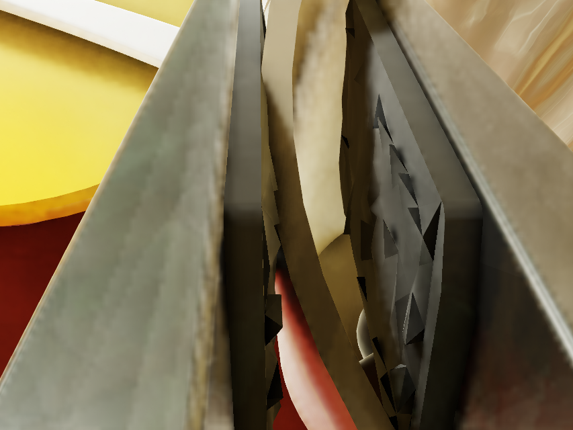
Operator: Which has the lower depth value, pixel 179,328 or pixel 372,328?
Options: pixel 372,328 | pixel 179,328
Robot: pixel 179,328
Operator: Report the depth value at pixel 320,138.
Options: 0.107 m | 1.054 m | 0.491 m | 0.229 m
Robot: 0.107 m
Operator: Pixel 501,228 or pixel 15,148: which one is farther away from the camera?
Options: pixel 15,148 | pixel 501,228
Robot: pixel 15,148
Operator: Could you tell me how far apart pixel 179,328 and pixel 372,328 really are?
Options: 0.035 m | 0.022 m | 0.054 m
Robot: 0.035 m
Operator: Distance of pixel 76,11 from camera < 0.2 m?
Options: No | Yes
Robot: Yes
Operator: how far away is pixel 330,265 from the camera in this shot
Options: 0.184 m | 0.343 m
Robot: 0.184 m
